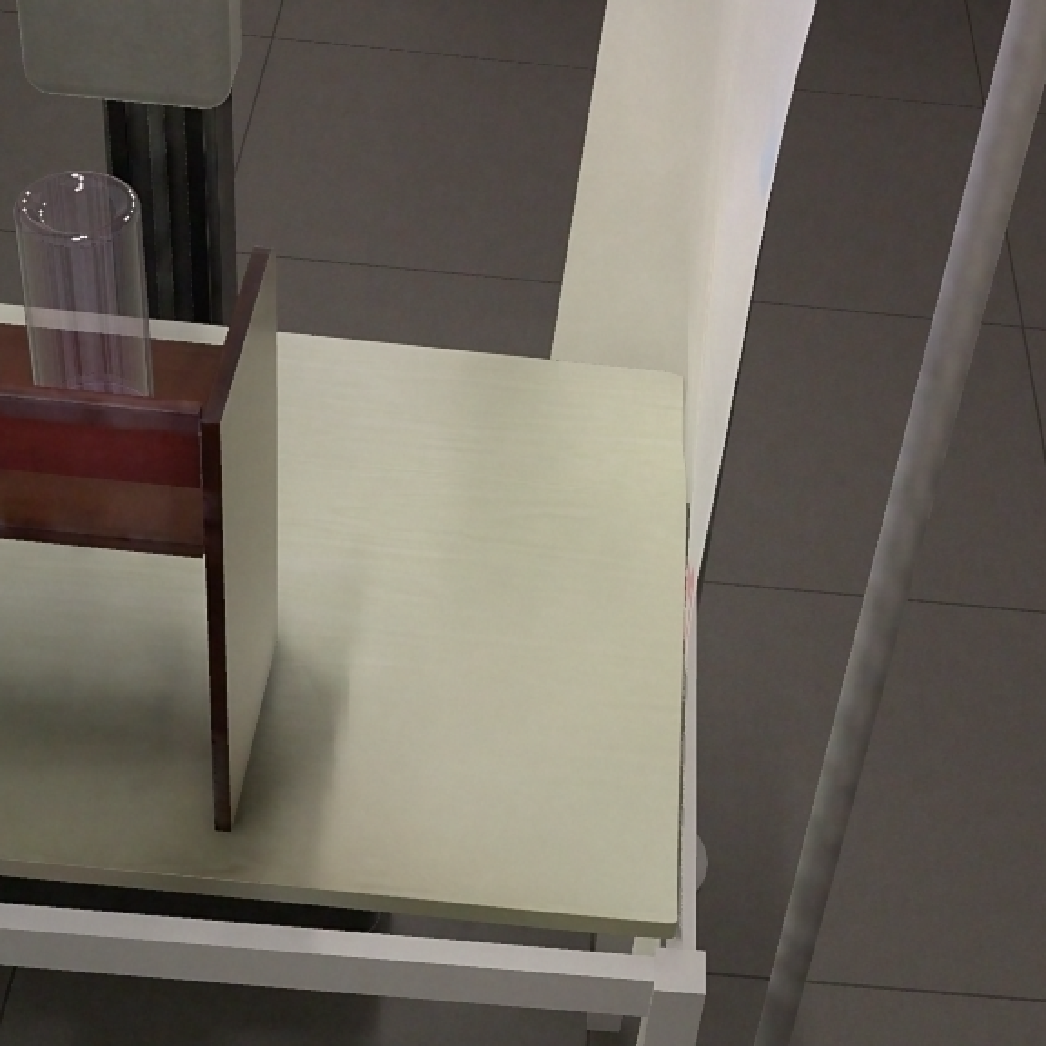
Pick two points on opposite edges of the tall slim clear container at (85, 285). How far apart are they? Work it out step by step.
Actual size ≈ 7.1 cm
Edges: (22, 290), (147, 281)
Size in pixels = sqrt((147 - 22)^2 + (290 - 281)^2) = 125 px
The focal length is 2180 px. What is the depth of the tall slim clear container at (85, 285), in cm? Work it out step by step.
Depth = focal length * actual size / size in pixels = 2180 * 7.1 / 125 = 123.8 cm
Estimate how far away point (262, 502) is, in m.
1.45
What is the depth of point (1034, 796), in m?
2.57
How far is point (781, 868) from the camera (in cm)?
245.7
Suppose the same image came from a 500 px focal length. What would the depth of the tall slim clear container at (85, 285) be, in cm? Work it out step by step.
Depth = focal length * actual size / size in pixels = 500 * 7.1 / 125 = 28.4 cm
